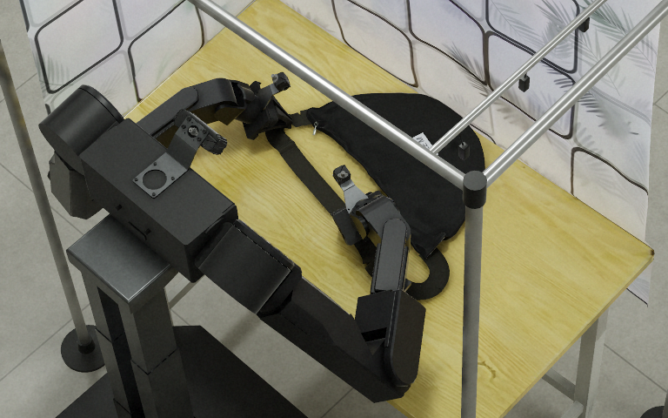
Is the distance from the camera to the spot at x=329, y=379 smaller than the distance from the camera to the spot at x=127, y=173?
No

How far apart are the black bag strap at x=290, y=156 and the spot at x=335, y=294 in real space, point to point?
Roughly 33cm

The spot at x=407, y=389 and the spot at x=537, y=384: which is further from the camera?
The spot at x=537, y=384

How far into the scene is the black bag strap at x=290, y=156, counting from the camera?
Roughly 380cm

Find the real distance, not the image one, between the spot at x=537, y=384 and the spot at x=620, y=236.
Roughly 75cm

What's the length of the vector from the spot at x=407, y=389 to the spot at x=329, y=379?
Roughly 102cm

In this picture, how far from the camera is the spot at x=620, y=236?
Roughly 367cm

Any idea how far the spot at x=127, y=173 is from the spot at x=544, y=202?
Roughly 91cm

